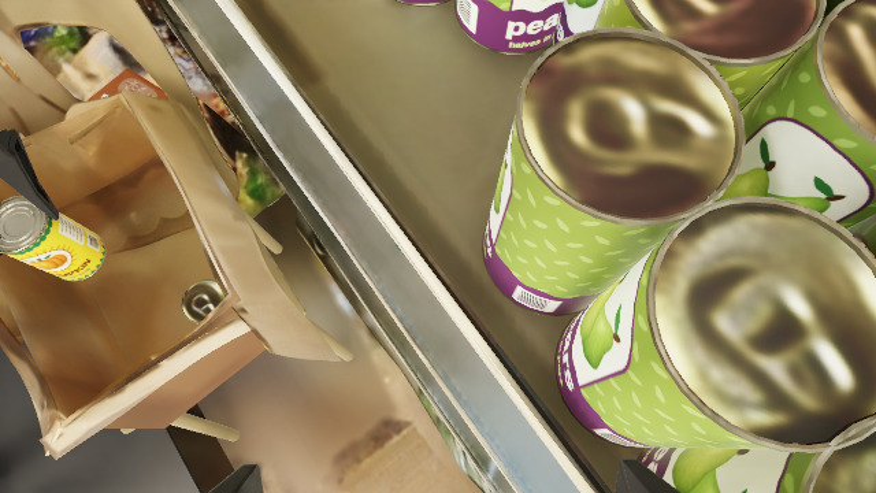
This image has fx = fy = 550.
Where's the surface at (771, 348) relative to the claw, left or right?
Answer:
It's right for the surface at (771, 348).
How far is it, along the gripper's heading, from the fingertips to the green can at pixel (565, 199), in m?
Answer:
About 0.044 m.
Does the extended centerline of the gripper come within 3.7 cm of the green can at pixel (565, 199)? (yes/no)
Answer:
no
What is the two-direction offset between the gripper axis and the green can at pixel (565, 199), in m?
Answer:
You'd move 0.030 m right and 0.044 m up.
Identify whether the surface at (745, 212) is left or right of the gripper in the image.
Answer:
Right, no doubt.
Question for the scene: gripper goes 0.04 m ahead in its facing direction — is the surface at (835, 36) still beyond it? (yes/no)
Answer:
yes
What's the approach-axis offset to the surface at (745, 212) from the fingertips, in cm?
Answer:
4.3 cm forward.
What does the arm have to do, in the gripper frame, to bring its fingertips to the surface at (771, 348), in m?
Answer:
Shift 0.072 m right, 0.017 m up and 0.021 m forward.
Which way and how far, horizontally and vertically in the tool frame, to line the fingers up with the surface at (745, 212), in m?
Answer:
The sideways and vertical offset from the gripper's axis to the surface at (745, 212) is 0.073 m right and 0.040 m up.
